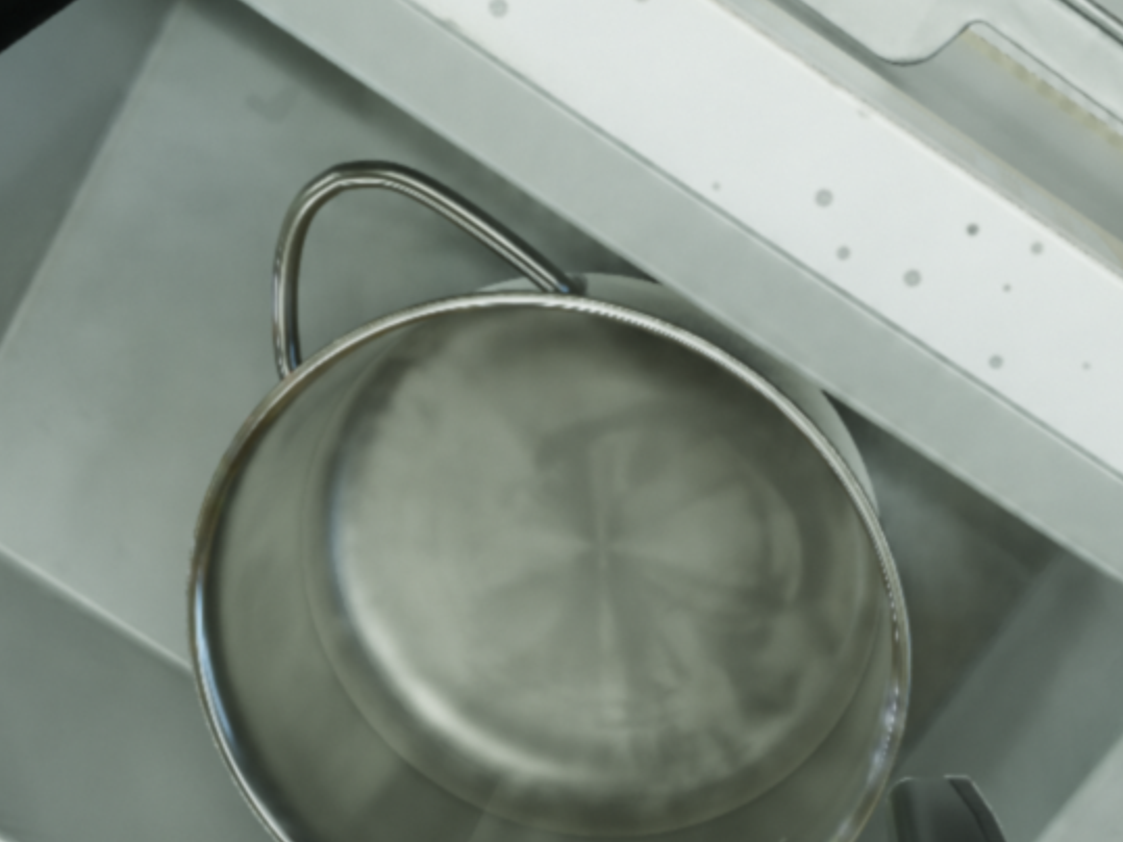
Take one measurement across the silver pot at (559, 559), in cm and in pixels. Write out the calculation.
Real span ≈ 13.0 cm
Edges: (218, 465), (889, 778)
Span in pixels = √((889 − 218)² + (778 − 465)²) = 740 px
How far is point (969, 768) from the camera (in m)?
0.343
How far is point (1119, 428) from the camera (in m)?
0.283
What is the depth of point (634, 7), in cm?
27.4
